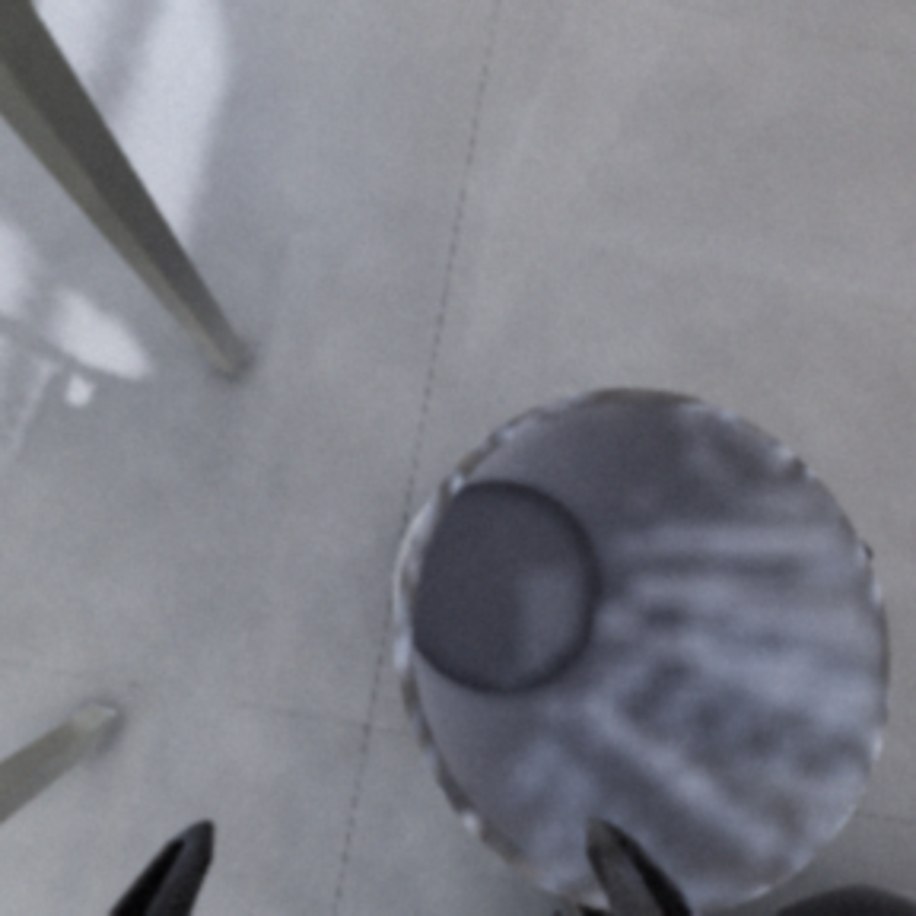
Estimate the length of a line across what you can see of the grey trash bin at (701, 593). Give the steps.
True size ≈ 22.4 cm
Edges: (395, 650), (890, 650)
Apparent size = 890 − 395 = 495 px
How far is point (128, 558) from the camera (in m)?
0.46
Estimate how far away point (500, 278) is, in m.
0.52
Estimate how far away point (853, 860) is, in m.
0.46
